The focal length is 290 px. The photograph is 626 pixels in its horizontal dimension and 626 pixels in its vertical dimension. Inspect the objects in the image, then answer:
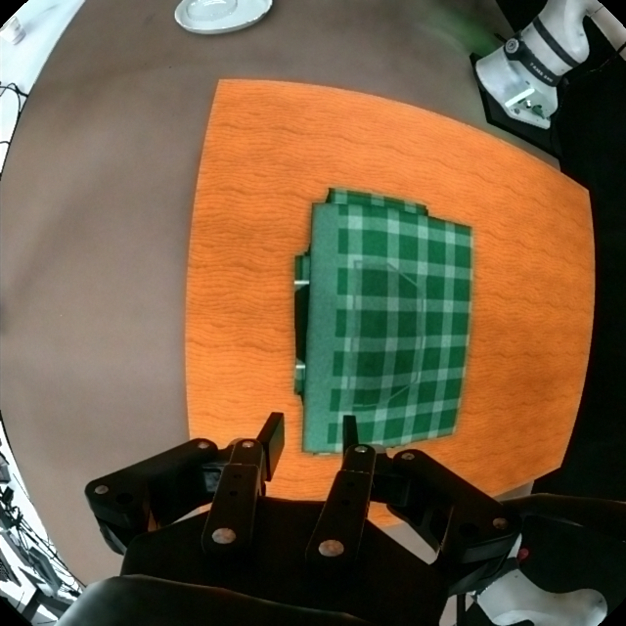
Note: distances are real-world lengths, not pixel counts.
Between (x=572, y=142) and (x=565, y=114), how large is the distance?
0.078 metres

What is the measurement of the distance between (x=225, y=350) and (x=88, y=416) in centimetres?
30.0

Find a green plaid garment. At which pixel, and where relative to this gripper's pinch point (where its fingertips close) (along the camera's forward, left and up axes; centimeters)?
(411,370), offset (14.8, -10.7, 0.3)

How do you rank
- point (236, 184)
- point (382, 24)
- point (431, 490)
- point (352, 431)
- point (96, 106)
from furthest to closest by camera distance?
point (382, 24), point (96, 106), point (236, 184), point (352, 431), point (431, 490)

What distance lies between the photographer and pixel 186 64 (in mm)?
328

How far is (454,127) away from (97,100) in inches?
22.65

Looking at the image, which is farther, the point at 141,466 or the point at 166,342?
the point at 166,342

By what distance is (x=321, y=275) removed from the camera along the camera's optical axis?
28.1 cm

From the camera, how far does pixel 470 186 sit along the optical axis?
318 mm

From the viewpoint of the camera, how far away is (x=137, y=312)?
1.154 ft

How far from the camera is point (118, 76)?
1.011 ft

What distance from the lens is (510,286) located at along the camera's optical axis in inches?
13.27

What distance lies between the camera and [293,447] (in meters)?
0.305

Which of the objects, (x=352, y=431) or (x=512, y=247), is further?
(x=512, y=247)

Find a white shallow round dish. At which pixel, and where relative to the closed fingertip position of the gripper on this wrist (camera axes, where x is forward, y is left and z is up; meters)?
(250, 13), offset (0.176, 0.116, 0.627)

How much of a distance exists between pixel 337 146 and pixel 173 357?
338mm

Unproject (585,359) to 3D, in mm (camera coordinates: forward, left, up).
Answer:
(385, -528, -90)

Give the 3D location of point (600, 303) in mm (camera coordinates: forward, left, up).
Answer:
(385, -580, 19)

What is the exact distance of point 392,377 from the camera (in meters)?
0.294
